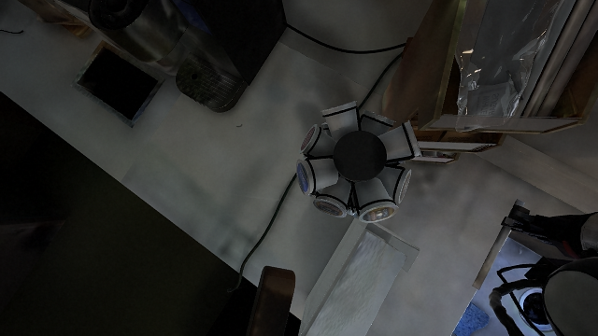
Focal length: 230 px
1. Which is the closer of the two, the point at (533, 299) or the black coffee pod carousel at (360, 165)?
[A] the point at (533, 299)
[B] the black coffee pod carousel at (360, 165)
B
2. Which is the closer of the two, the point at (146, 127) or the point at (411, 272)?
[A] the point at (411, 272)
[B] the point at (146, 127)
A
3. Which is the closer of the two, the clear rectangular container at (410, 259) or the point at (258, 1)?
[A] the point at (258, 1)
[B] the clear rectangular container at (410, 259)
B
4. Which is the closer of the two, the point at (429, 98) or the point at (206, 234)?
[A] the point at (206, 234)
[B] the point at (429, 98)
B
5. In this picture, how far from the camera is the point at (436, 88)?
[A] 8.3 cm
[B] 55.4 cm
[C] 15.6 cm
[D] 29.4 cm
D
